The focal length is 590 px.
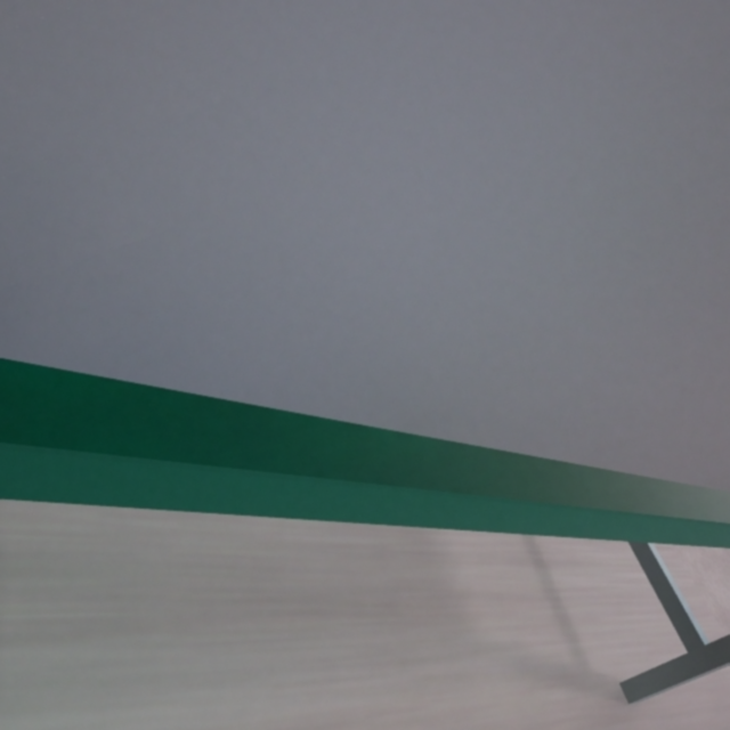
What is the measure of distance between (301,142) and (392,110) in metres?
0.025

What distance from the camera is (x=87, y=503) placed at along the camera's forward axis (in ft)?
0.613

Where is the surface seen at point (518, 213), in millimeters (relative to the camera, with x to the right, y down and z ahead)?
(48, -47, 184)

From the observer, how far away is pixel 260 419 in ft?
0.685

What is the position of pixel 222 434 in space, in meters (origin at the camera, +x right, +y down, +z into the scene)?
(-0.047, 0.023, 0.196)

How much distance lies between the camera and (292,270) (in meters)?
0.177

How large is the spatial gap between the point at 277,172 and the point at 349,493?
0.390 feet

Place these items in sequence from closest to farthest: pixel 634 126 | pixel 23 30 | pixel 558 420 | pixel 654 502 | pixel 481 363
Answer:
pixel 23 30 < pixel 634 126 < pixel 481 363 < pixel 558 420 < pixel 654 502

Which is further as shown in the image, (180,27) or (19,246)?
(19,246)

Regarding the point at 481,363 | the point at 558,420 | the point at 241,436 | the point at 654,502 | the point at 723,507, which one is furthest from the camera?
the point at 723,507

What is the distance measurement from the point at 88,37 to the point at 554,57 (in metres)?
0.111

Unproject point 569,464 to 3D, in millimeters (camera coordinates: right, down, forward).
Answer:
(103, 50, 299)

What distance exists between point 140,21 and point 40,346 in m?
0.094

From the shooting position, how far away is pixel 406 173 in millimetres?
165

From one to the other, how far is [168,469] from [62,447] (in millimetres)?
31

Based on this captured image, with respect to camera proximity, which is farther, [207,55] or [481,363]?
[481,363]

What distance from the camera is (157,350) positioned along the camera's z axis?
184mm

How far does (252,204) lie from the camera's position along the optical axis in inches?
6.26

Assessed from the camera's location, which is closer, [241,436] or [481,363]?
[241,436]

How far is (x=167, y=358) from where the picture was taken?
0.615ft

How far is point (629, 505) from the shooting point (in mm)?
303

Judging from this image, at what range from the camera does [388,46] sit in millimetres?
140

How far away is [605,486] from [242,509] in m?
0.190
